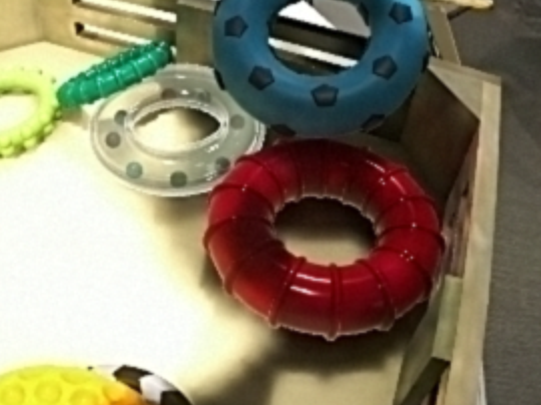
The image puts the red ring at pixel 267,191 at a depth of 213 millimetres.
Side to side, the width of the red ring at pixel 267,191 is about 89 millimetres.
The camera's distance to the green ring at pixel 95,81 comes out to 230 millimetres.
